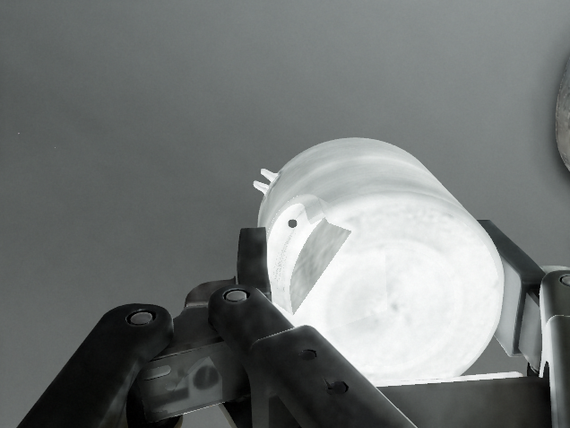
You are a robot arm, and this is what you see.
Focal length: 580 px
Q: In this picture, how far from the camera is pixel (174, 131)? In centimeters, please. Round it.
A: 35 centimeters
Q: In this picture, how far from the camera is pixel (557, 256)? In centimeters, please. Round it.
A: 39 centimeters
Q: In this picture, how far from the camera is pixel (71, 103)? In centimeters, please. Round it.
A: 34 centimeters
